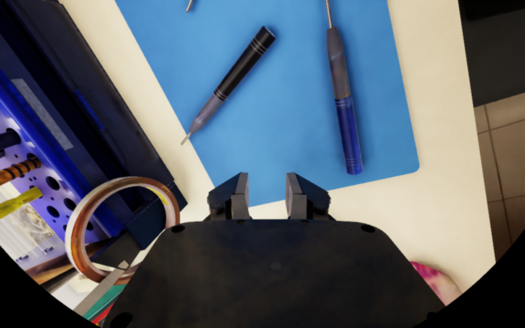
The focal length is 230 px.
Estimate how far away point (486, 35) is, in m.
0.52
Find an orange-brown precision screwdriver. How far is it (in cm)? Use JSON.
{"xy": [12, 173], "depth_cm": 15.2}
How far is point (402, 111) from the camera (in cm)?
17.1
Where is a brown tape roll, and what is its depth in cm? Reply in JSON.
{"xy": [81, 210], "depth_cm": 16.4}
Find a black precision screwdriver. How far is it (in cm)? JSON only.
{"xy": [260, 44], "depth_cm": 16.5}
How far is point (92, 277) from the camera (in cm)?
17.0
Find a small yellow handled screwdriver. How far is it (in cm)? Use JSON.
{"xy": [14, 202], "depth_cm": 16.9}
